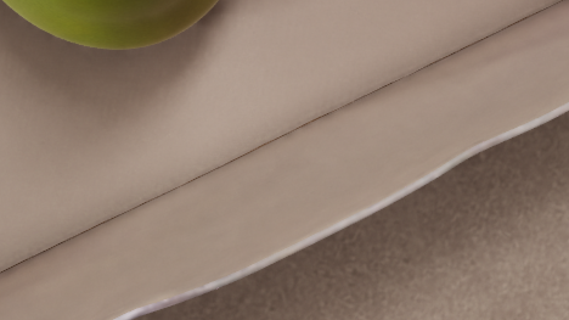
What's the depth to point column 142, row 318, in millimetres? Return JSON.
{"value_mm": 303}
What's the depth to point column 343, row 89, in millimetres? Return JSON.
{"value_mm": 303}
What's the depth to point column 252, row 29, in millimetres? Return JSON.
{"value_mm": 298}
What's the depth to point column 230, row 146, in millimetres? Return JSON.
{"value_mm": 300}
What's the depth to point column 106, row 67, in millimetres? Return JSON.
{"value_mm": 293}
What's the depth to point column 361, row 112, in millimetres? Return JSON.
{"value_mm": 280}
